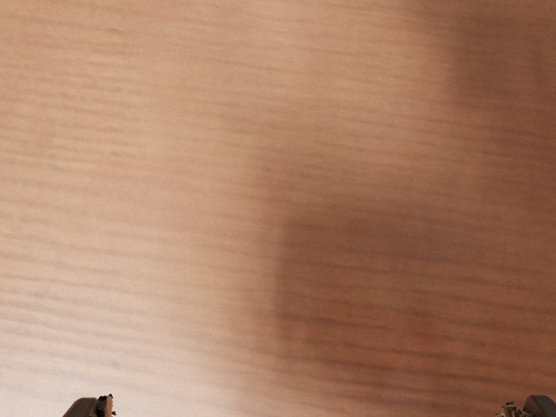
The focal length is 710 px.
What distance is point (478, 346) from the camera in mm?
204

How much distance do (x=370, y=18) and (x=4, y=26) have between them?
11.1cm

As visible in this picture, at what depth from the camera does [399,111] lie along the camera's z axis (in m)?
0.212

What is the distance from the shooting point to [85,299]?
20.2 centimetres

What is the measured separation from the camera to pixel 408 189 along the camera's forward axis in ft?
0.686

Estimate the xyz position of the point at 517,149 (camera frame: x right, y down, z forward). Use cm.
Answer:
(7.1, -1.8, 21.2)

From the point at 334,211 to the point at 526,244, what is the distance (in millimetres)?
57

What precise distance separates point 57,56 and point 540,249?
0.154 meters

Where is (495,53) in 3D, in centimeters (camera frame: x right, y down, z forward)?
(6.6, -4.7, 21.6)

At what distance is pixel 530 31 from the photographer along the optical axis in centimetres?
21.7

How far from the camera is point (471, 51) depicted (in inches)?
8.48

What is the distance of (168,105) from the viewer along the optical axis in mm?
210

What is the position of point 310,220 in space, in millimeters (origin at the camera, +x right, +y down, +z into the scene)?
(9, 3, 207)

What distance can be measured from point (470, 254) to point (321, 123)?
0.191 ft

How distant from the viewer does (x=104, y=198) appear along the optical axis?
206 mm

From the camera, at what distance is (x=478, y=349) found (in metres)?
0.204

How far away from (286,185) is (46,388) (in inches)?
3.53

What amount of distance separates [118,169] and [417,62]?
3.74 inches
